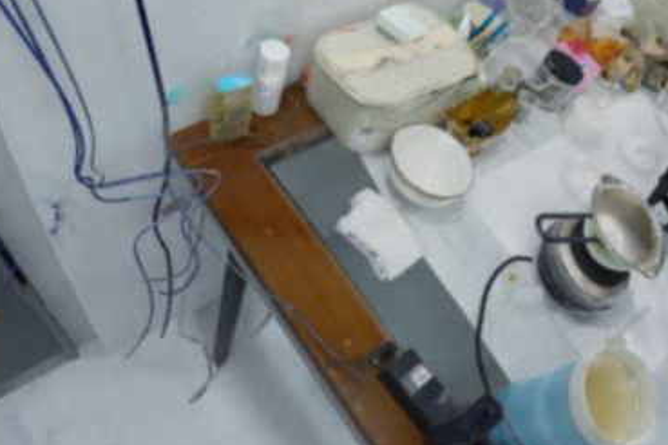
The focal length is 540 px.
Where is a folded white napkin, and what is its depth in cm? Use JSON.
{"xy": [386, 250], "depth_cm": 62.5}
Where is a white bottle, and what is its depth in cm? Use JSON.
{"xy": [268, 93], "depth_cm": 64.1}
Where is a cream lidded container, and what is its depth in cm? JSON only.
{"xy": [362, 76], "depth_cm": 58.8}
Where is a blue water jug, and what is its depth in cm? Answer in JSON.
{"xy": [558, 433], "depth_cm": 44.5}
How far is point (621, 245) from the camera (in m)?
0.580
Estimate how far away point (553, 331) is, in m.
0.621
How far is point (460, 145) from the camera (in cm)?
64.0
